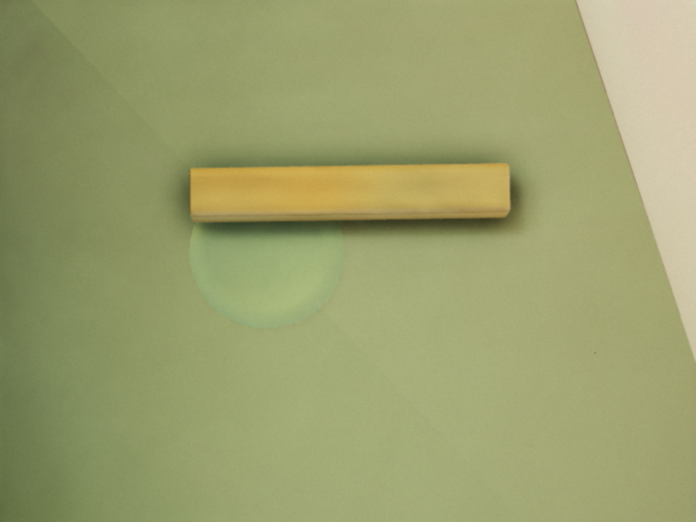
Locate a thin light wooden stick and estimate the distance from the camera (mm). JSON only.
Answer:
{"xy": [391, 188], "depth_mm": 402}

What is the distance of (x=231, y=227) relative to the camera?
41.1 centimetres

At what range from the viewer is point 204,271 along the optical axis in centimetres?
40.9

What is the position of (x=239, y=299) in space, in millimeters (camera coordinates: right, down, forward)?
(-24, 8, 409)

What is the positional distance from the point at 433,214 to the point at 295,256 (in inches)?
1.26

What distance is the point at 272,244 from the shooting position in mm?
411

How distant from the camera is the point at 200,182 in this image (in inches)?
15.83

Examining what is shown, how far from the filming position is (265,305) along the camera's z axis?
409 millimetres

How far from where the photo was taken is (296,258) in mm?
411

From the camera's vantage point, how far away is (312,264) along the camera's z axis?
41.0cm

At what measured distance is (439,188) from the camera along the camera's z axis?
403 mm

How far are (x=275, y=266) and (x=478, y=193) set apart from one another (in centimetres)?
4.7

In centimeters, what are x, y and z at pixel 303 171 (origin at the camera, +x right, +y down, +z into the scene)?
(-1.0, -1.9, 40.3)
